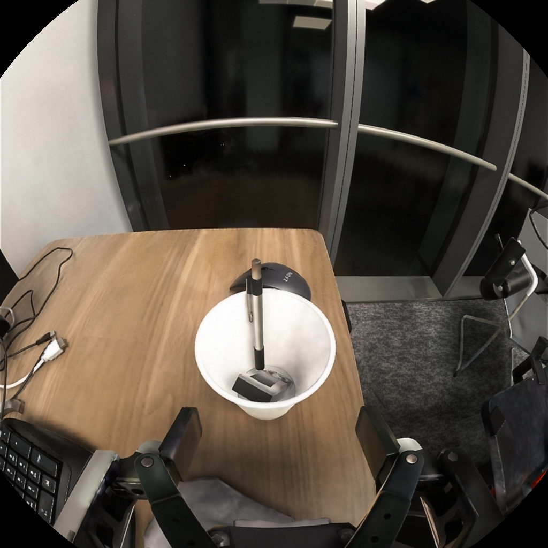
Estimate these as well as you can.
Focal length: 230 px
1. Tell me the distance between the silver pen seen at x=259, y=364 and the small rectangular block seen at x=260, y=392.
5.8 cm
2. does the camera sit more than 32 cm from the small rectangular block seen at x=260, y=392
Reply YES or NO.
NO
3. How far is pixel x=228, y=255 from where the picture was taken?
37.9 cm
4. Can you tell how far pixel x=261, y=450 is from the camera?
16.8 cm
